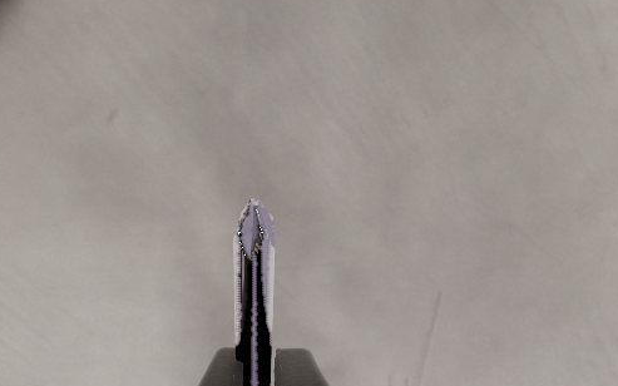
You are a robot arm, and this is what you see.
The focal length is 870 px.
Does the camera see the spot at (98,127) at a greater distance than the spot at (319,345)? Reply YES or NO.
NO

Estimate the distance between the camera and the spot at (169,323).
20cm

Report the depth value at the spot at (607,297).
20cm

For this image, determine the depth of the spot at (419,257).
19cm

How far back from the lens is the spot at (179,211)?
18cm

Camera-to-spot at (433,196) range?
18cm

